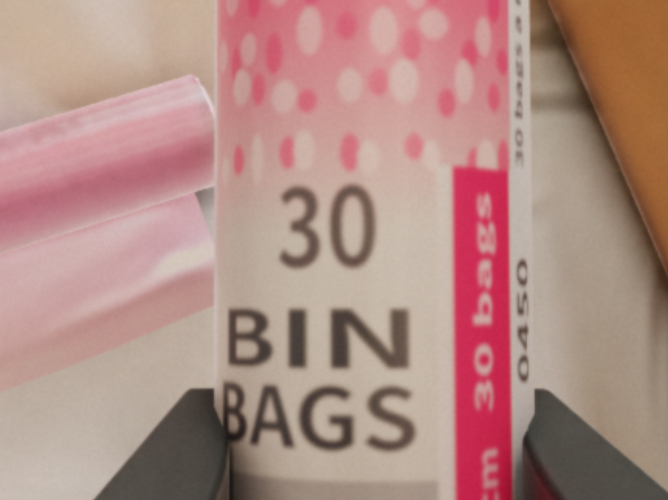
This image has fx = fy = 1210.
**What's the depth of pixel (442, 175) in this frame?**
The camera is 9.3 cm from pixel (442, 175).

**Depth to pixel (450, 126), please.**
The depth is 9.4 cm.

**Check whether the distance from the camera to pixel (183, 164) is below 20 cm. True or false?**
False.

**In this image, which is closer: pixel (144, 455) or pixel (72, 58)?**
Pixel (144, 455) is nearer the lens.

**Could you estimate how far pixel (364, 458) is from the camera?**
Estimated at 9.1 cm.

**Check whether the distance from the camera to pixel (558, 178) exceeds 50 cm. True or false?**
False.

